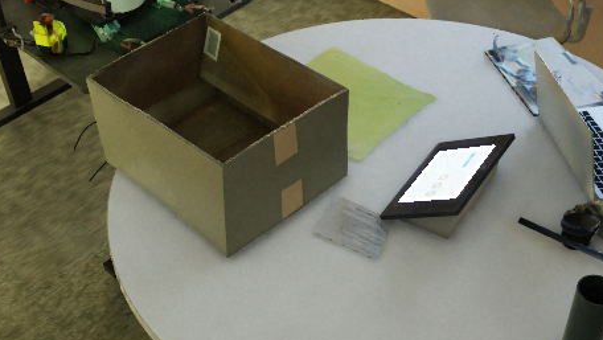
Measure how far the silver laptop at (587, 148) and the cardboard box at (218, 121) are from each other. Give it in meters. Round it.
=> That's roughly 0.9 metres.
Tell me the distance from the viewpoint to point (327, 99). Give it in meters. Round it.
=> 1.8 metres, roughly.
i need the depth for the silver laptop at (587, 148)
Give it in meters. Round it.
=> Looks like 1.8 metres.
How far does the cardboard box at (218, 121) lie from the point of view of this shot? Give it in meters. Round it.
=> The camera is 2.1 metres from the cardboard box at (218, 121).
